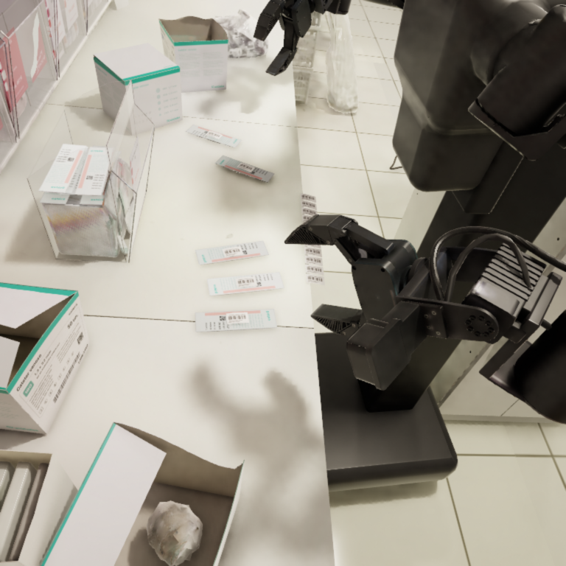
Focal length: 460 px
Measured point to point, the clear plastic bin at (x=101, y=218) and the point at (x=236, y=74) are 77.1 centimetres apart.
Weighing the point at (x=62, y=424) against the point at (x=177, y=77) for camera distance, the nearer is the point at (x=62, y=424).
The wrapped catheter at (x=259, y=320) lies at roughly 70.7 centimetres from the camera.
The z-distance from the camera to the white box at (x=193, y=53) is 110.6 centimetres.
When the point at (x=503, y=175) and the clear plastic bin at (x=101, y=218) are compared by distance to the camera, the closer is the clear plastic bin at (x=101, y=218).
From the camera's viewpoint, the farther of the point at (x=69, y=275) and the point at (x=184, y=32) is the point at (x=184, y=32).
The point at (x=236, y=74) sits 127.2 centimetres from the camera.
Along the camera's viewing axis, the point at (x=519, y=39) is 53.8 centimetres out.
